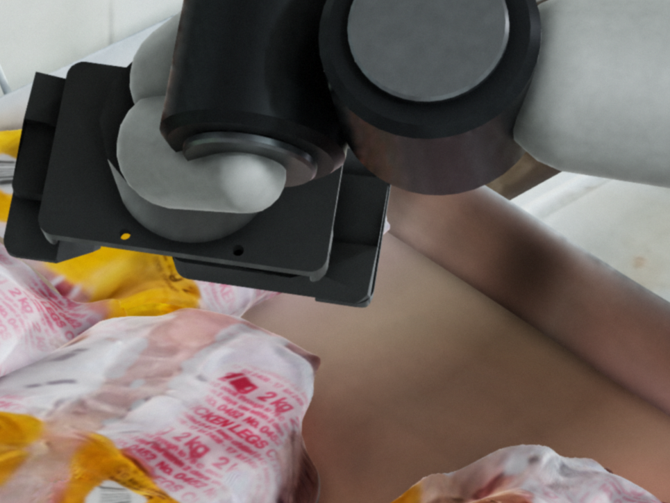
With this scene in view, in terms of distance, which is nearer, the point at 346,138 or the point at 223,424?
the point at 346,138

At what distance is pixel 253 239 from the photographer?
2.678ft

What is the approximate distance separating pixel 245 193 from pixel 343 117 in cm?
4.3

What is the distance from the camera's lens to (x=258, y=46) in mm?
701

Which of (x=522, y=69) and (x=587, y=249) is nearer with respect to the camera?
(x=522, y=69)

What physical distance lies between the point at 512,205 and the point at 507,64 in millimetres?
707

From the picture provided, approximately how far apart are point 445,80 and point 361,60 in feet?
0.08

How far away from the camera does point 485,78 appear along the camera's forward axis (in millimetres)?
663

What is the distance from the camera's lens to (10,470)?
1207mm

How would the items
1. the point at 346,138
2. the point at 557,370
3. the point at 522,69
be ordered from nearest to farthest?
the point at 522,69 < the point at 346,138 < the point at 557,370

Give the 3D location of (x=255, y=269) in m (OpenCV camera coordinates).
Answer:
(-0.028, 0.006, 0.820)

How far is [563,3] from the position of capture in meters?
0.68

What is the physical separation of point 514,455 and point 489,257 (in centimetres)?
20.8

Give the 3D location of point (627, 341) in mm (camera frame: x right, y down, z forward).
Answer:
(167, 51, 1345)

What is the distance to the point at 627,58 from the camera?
0.66 metres

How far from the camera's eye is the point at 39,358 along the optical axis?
1.31m

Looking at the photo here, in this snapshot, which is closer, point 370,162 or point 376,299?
point 370,162

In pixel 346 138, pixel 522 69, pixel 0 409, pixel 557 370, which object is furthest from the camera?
pixel 557 370

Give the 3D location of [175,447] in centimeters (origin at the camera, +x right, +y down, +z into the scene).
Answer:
(-8.4, 10.3, 123.9)

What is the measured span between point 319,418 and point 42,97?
51.2cm

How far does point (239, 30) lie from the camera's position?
70.4 centimetres

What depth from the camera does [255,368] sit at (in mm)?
1295

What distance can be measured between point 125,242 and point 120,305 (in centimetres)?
53.5
